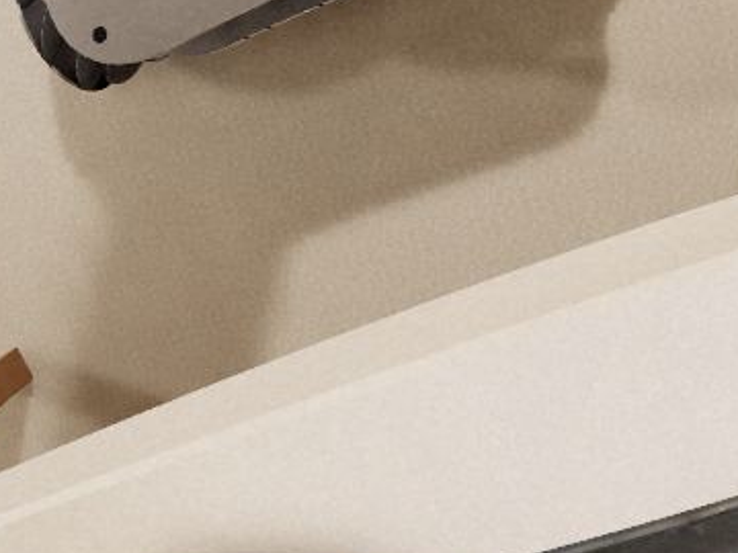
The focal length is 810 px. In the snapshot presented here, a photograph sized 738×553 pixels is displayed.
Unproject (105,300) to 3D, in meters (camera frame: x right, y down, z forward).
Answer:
(-0.325, 0.022, 0.959)

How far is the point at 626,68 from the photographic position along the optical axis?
0.770 metres

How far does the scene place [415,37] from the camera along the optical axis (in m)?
0.803

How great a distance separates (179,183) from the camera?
897 millimetres

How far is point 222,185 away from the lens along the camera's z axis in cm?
88.8

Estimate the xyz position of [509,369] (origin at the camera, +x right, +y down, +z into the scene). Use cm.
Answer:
(1.7, 1.2, 9.9)

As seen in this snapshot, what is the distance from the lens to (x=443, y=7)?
0.789 m

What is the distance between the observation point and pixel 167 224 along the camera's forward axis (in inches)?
36.00

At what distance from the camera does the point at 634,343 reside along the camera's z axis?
0.310 ft

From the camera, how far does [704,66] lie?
2.468 feet

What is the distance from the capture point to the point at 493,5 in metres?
0.778

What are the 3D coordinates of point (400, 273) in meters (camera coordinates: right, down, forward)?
(0.035, -0.003, 0.879)
